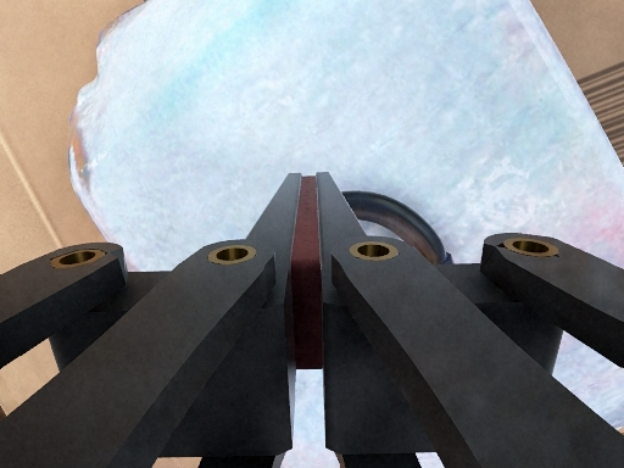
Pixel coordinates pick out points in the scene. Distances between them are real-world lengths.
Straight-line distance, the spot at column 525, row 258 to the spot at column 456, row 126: 12.6 cm.
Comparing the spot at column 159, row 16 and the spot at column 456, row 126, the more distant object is the spot at column 159, row 16.
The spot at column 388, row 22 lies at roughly 14.9 cm from the camera.
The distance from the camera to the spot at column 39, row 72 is 26.1 cm.
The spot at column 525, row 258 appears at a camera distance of 4.2 cm.
